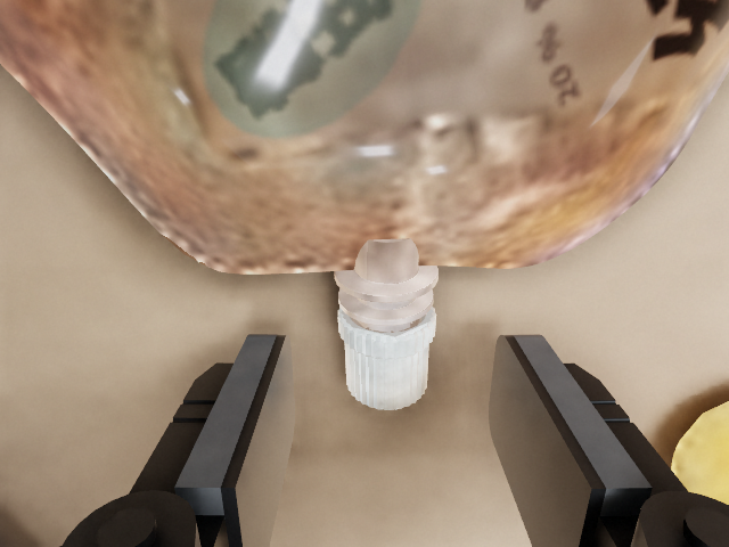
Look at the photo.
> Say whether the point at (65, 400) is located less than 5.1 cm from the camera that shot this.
nope
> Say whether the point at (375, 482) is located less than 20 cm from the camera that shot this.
yep
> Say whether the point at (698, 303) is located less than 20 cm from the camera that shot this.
yep
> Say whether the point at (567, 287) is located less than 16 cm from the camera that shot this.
yep
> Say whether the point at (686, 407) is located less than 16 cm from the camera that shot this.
yep
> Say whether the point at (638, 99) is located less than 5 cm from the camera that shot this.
nope
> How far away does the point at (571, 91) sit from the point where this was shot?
roughly 6.5 cm
